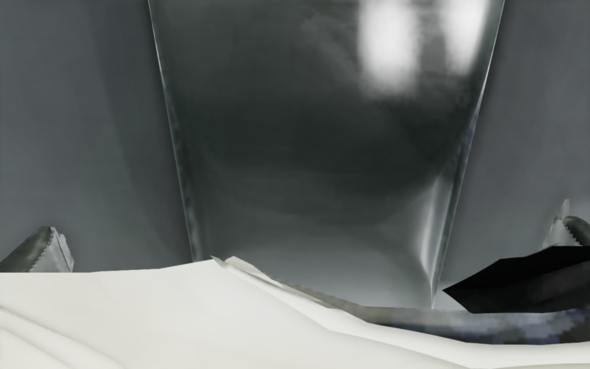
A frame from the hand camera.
What's the front-to-back distance from the surface at x=473, y=36 to the surface at x=159, y=164, relative to the camera?
[a] 2.4cm [b] 4.5cm [c] 1.3cm [d] 0.7cm
-> b
Between the surface at x=78, y=170 and the surface at x=347, y=211, which is further from where the shot was taken?
[a] the surface at x=347, y=211 [b] the surface at x=78, y=170
-> b
How far is the surface at x=532, y=83 from me, looking through this camera?
[a] 65.8cm [b] 37.0cm [c] 11.7cm [d] 20.8cm
-> c
How far is the surface at x=347, y=211 to the surface at x=532, y=83?
[a] 2.9cm [b] 1.1cm [c] 1.8cm [d] 4.6cm
-> d
Pick the farther one: the surface at x=5, y=80 or the surface at x=519, y=259.
[a] the surface at x=519, y=259 [b] the surface at x=5, y=80
-> b
